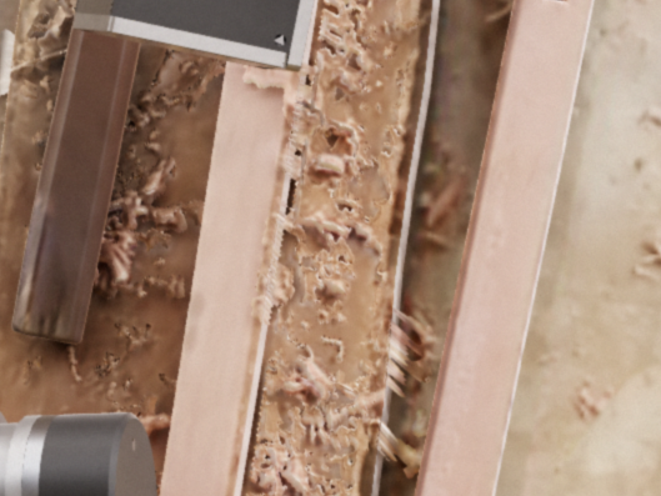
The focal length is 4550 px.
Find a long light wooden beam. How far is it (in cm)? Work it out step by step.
Pixel: (455, 426)
Endpoints: (464, 244), (541, 260)
Size in pixels = √((541 - 464)² + (260 - 244)²) = 79 px
Real size ≈ 3.3 cm
Distance from the camera = focal length · real size / size in pixels = 4550 · 3.3 / 79 = 190.1 cm
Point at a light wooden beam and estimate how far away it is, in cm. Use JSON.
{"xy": [221, 365], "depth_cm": 182.7}
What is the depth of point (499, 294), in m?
1.881
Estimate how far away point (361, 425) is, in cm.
186.5
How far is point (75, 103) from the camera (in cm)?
184.9
